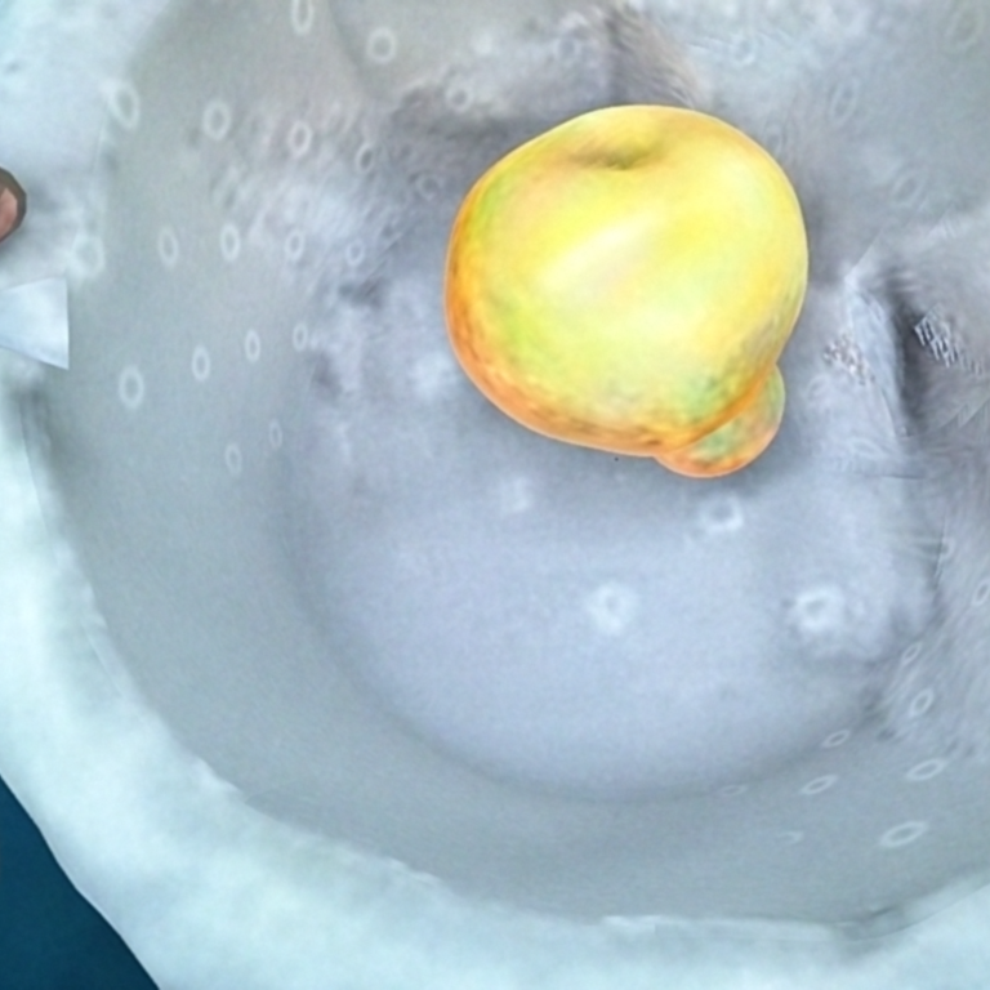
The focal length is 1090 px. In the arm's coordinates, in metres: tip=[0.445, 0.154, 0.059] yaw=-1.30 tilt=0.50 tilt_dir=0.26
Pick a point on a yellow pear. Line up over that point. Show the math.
Yellow pear: at (668, 357)
Spot straight below the gripper: (562, 775)
Error right in the image ≈ 0.021 m
Error up in the image ≈ 0.074 m
Image right, in the arm's axes = (cos(yaw), sin(yaw)) = (cos(-1.30), sin(-1.30)) = (0.267, -0.964)
Image up, in the arm's axes = (-sin(yaw), cos(yaw)) = (0.964, 0.267)
Move = error right × image right + error up × image up = 0.021 × (0.267, -0.964) + 0.074 × (0.964, 0.267) = (0.077, 0.000) m
Goal = tip + move = (0.445, 0.154) + (0.077, 0.000) = (0.522, 0.154) m
Distance to move = √(0.077² + 0.000²) = 0.077 m
Lined up before the move (within 0.02 m)? 0.077 ≥ 0.02, so no
